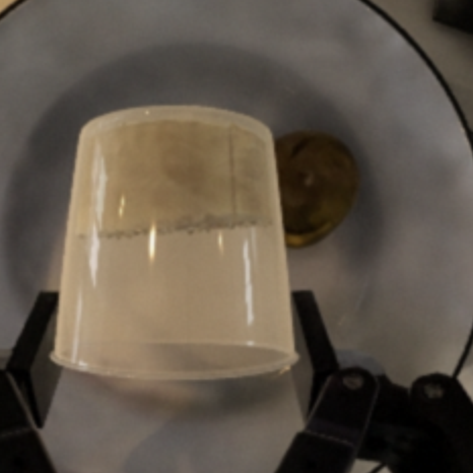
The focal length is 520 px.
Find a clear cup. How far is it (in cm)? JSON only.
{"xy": [191, 289], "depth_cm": 11.3}
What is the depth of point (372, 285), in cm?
27.1
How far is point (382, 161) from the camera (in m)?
0.257
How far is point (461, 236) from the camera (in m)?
0.198
